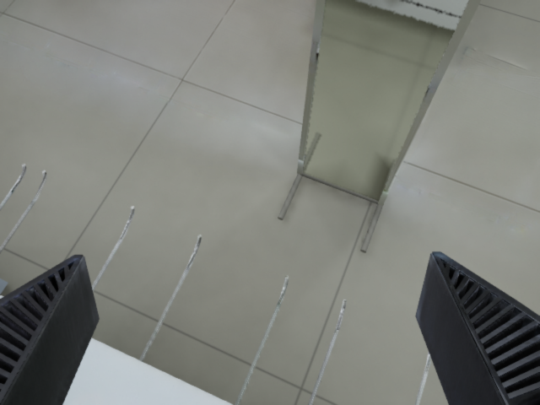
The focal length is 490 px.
Of the spot at pixel 382,193 and the spot at pixel 396,81, the one nearer the lens is the spot at pixel 396,81.
The distance between the lens and the spot at pixel 489,307 is 12.6 centimetres.
The scene depth at the spot at pixel 41,283 is 13.6 centimetres.
